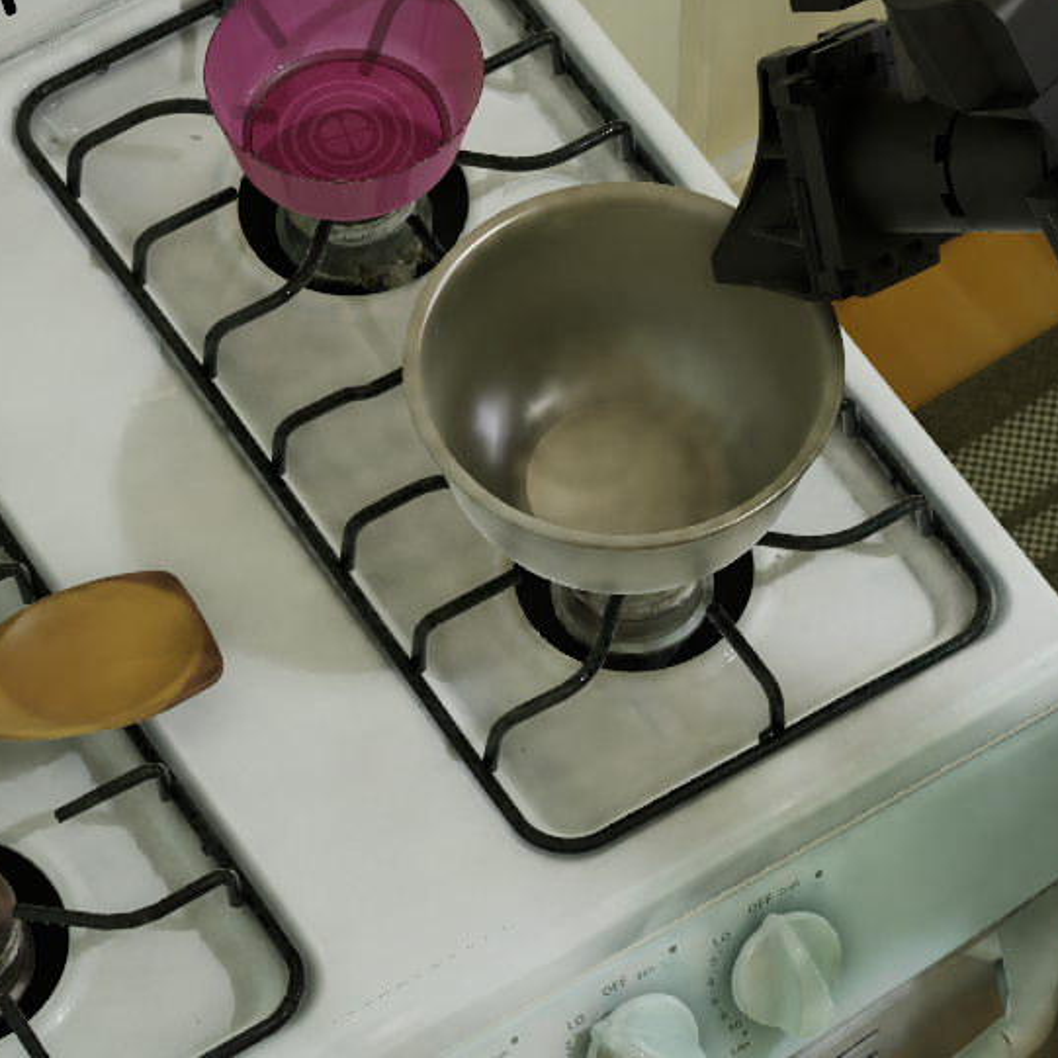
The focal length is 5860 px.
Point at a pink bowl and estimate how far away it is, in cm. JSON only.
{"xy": [304, 30], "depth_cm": 255.6}
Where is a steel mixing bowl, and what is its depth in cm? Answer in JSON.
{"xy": [568, 335], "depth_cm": 244.3}
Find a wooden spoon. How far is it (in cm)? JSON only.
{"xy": [79, 669], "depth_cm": 239.0}
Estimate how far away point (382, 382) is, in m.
2.48
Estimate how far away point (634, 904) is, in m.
2.37
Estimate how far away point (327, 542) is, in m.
2.46
